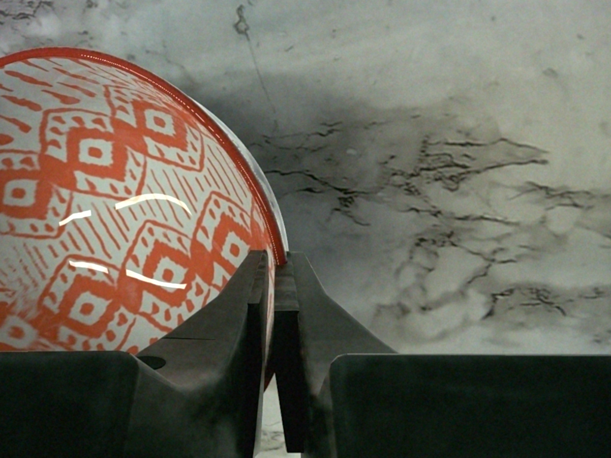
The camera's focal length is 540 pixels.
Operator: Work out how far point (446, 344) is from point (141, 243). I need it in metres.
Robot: 0.118 metres
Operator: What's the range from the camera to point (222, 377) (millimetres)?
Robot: 71 millimetres
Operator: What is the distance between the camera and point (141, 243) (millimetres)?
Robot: 195 millimetres
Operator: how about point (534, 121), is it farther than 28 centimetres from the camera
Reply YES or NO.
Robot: NO
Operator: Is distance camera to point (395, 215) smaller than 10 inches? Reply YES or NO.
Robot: YES
